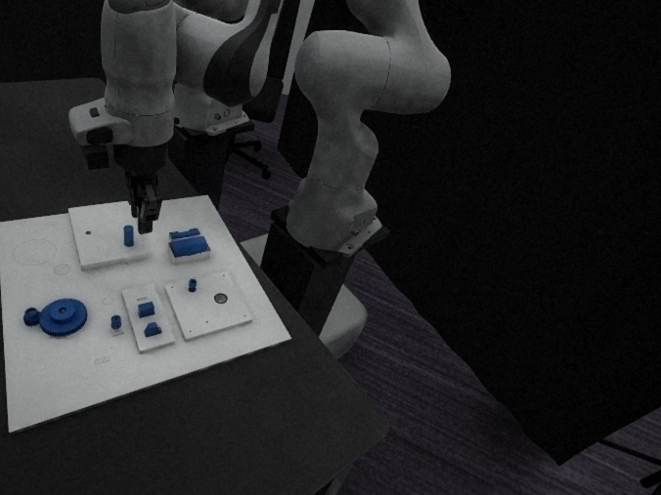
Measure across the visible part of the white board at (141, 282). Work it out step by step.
Physical size ≈ 38.5 cm
Opposite edges: (3, 329), (240, 250)
Size in the image = √((240 - 3)² + (329 - 250)²) = 250 px
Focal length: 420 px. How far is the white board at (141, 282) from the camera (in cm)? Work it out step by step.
Depth = focal length · physical size / size in the image = 420 · 38.5 / 250 = 64.7 cm
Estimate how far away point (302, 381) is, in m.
0.618
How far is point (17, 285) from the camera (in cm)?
63.5
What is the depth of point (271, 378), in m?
0.611
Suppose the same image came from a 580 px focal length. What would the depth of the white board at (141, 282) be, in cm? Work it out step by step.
Depth = focal length · physical size / size in the image = 580 · 38.5 / 250 = 89.3 cm
